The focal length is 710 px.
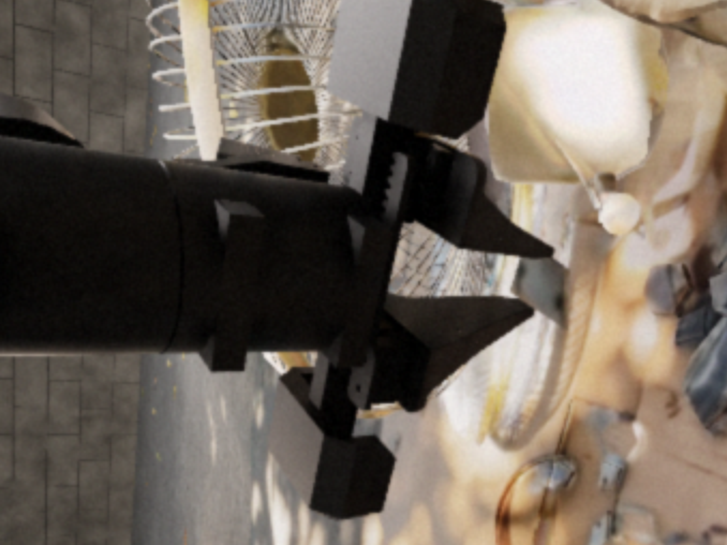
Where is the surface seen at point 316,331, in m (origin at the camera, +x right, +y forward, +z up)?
(-0.013, 0.234, -0.020)

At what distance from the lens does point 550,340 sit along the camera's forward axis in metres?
0.667

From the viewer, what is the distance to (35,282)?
191 mm

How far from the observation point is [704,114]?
0.534m

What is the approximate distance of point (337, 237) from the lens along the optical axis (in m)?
0.230

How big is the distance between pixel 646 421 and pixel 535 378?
15.8 cm

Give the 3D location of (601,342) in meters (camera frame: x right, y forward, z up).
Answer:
(0.210, 0.598, -0.060)

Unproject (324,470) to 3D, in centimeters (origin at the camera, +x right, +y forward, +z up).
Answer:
(-1.3, 25.9, -7.4)

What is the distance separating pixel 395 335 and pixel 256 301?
0.068 meters

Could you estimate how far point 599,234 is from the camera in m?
0.624

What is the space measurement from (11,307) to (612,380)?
494 millimetres

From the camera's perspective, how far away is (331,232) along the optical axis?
0.229 meters

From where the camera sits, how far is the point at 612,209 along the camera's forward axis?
48.6 cm

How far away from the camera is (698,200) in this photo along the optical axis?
0.524 meters

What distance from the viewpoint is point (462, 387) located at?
0.812m

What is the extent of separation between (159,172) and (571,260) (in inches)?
19.94
